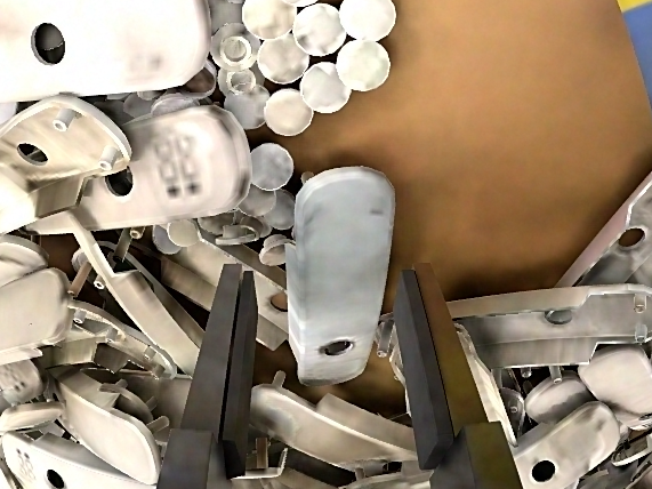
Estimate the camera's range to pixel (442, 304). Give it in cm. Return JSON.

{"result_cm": 9.1}

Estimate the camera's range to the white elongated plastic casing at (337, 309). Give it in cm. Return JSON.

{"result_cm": 12.1}

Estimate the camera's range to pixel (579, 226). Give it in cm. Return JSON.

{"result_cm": 11.4}

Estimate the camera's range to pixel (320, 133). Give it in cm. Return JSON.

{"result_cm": 10.8}

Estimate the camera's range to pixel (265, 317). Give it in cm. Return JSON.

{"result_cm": 15.4}

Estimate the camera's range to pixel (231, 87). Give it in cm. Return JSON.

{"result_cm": 9.4}

